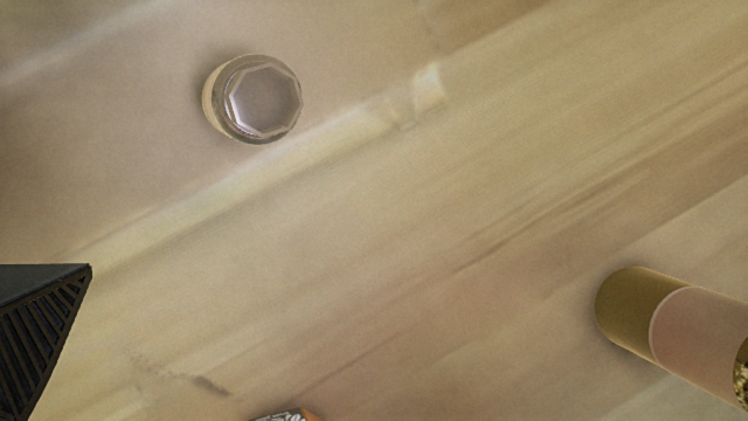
the spot at <706, 375> ahead of fingertips along the gripper's axis	20 centimetres
the small spice shaker ahead of fingertips along the gripper's axis	16 centimetres
the oil bottle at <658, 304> ahead of fingertips along the gripper's axis	24 centimetres
the spot at <662, 324> ahead of fingertips along the gripper's axis	23 centimetres
the spot at <265, 84> ahead of fingertips along the gripper's axis	16 centimetres
lateral correction for the oil bottle	right: 19 centimetres
